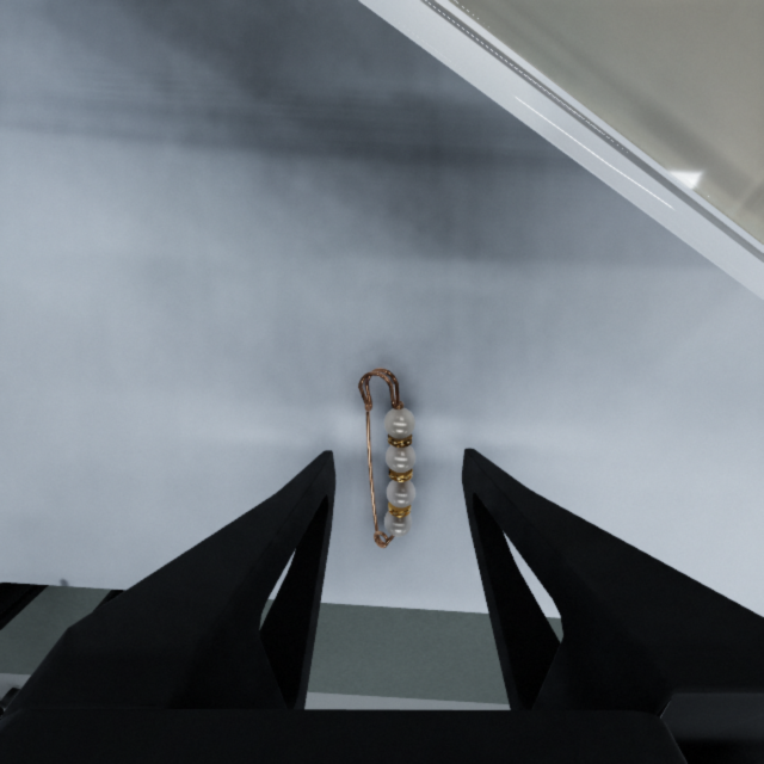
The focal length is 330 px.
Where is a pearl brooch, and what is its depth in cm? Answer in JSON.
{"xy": [401, 436], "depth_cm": 11.2}
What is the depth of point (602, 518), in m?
0.136
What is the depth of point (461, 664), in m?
1.198
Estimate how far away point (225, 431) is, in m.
0.124
